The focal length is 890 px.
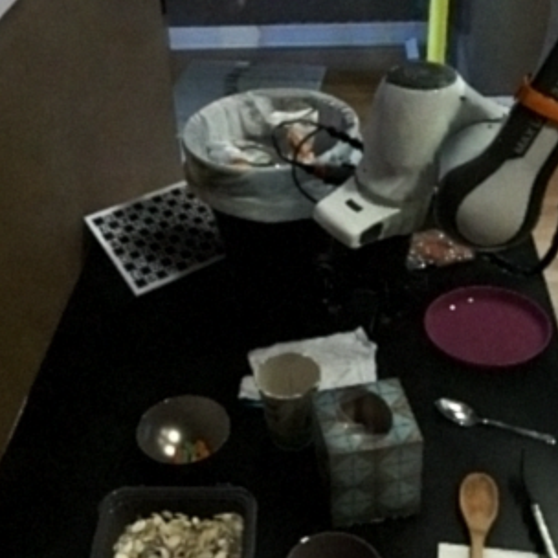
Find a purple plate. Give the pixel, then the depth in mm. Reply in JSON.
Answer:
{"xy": [461, 323], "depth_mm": 1398}

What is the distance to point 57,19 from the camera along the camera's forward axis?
148.1cm

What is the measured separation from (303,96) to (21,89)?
1.487 ft

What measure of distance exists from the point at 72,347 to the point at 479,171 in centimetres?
80.8

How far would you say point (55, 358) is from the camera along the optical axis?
1396 millimetres

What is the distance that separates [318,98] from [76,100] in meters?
0.44

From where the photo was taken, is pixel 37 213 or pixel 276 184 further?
pixel 37 213

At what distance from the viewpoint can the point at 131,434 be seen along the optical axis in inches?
49.38

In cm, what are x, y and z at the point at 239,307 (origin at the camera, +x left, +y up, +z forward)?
(6.6, -4.7, 147.4)

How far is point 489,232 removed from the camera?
849 millimetres

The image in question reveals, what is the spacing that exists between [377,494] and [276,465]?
16.9cm

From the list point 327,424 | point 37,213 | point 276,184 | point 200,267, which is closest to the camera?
point 327,424

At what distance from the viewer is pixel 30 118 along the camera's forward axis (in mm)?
1358

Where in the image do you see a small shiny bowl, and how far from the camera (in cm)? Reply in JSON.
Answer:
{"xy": [204, 423], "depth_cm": 123.0}

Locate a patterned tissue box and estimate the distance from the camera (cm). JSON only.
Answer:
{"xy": [366, 463], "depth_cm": 103.9}

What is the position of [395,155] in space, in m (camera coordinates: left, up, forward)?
(-0.119, 0.127, 0.915)

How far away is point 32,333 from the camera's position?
136.3 cm

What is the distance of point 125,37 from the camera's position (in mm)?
1901

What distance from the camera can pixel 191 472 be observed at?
1.15 meters
